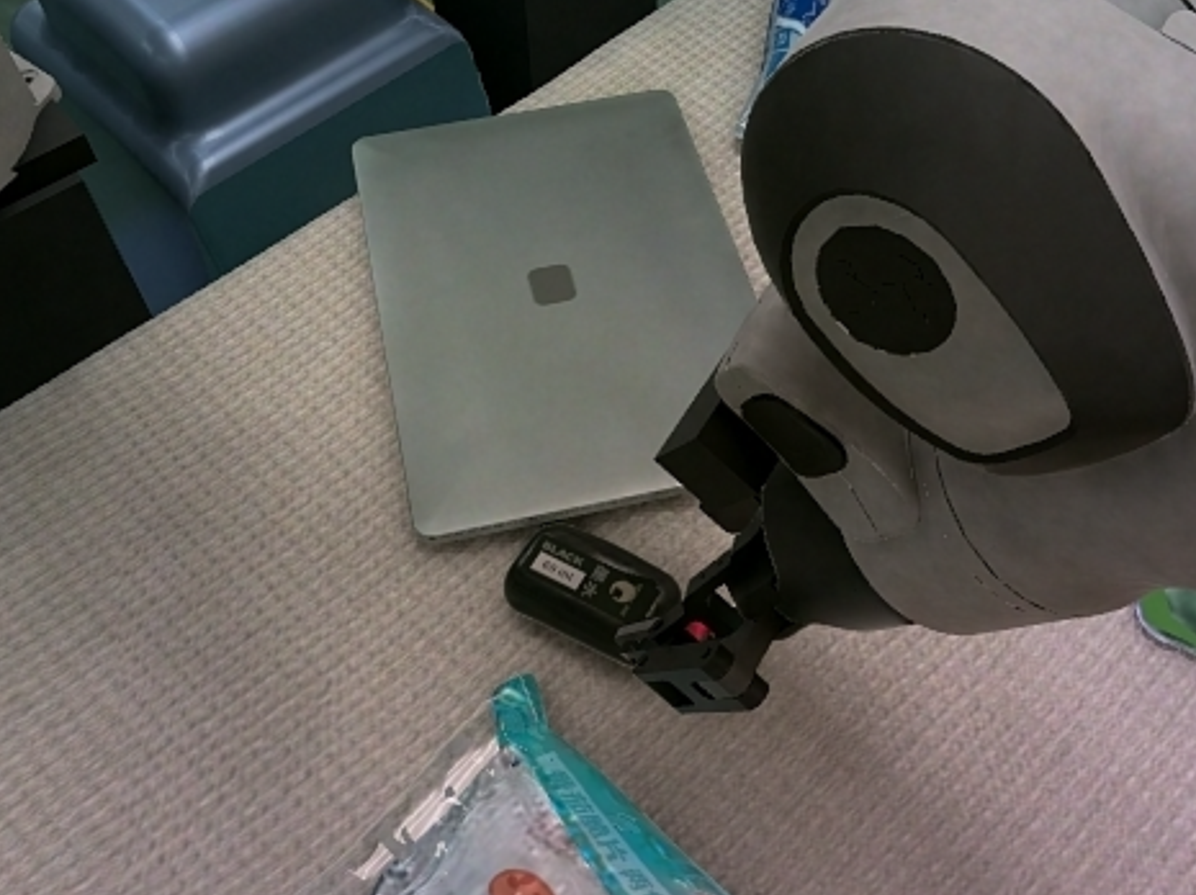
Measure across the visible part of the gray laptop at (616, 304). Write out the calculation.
Real size ≈ 21.2 cm
Opposite edges: (383, 343), (750, 283)
Size in the image = √((750 - 383)² + (343 - 283)²) = 372 px
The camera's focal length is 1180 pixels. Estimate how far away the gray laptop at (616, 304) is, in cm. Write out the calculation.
Distance from the camera = focal length × real size / size in the image = 1180 × 21.2 / 372 = 67.2 cm
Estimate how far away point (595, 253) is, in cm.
69.6
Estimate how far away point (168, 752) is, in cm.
54.5
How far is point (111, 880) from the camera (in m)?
0.512
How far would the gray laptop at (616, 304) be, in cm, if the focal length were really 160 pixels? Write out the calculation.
Distance from the camera = focal length × real size / size in the image = 160 × 21.2 / 372 = 9.1 cm
